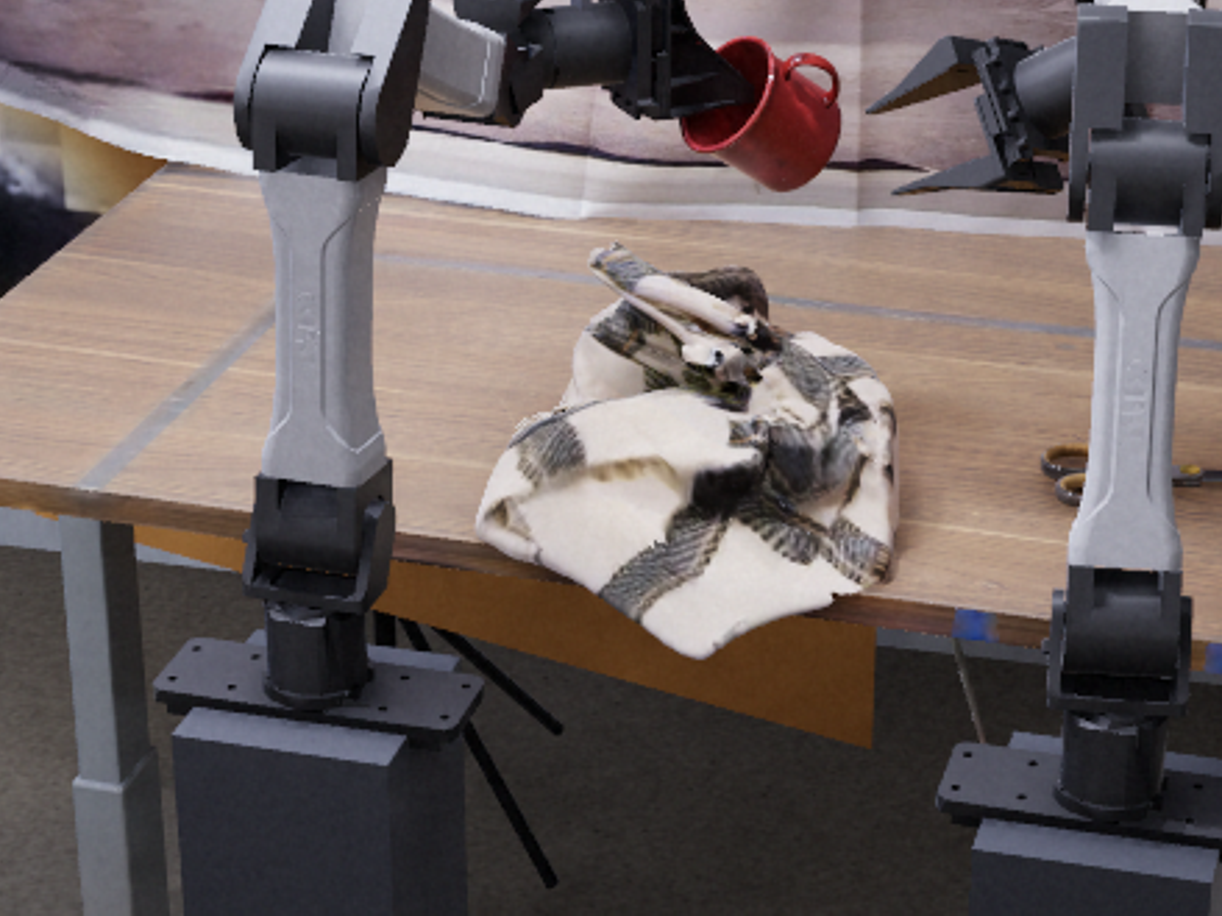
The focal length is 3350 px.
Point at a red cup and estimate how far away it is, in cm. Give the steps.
Pixel: (752, 135)
Edge pixels: (738, 172), (800, 53)
Apparent size = √((800 − 738)² + (172 − 53)²) = 134 px
Real size ≈ 9.6 cm
Depth = focal length × real size / apparent size = 3350 × 9.6 / 134 = 240.0 cm
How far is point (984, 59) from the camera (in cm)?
222.4
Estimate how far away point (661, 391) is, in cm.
233.3
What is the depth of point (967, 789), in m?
1.998
